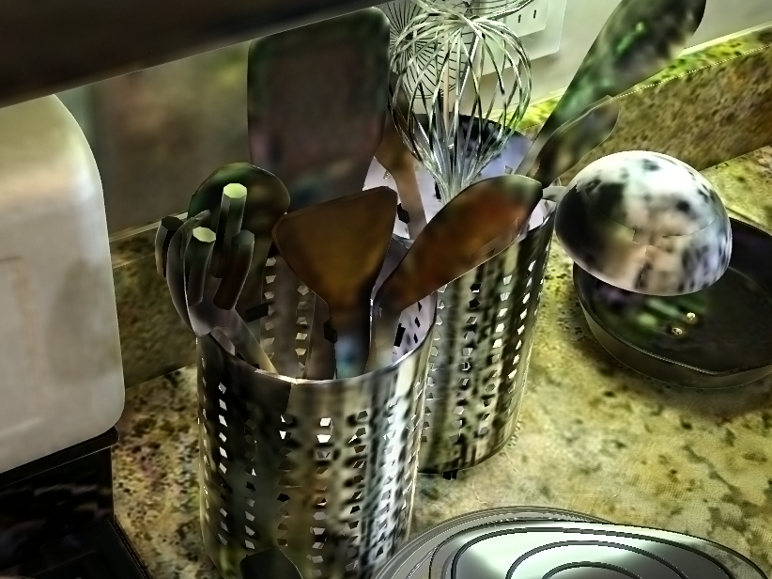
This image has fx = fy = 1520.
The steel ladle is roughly 3.1 inches across.
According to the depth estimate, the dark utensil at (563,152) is 31.7 inches from the camera.
